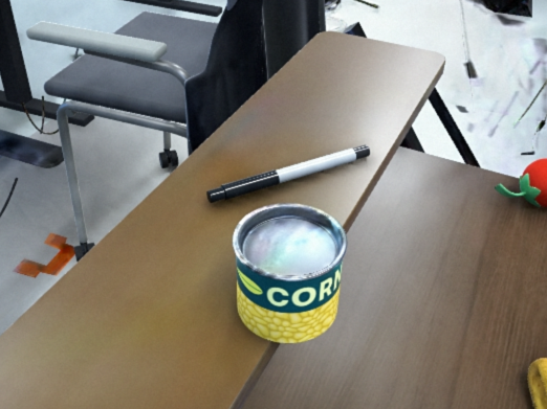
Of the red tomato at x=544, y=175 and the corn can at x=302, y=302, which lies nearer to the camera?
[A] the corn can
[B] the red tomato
A
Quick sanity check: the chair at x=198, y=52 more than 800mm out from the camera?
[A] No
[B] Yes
B
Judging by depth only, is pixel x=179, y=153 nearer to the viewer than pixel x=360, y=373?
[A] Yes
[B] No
B
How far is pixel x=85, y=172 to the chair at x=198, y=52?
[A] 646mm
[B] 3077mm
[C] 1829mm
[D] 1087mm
A
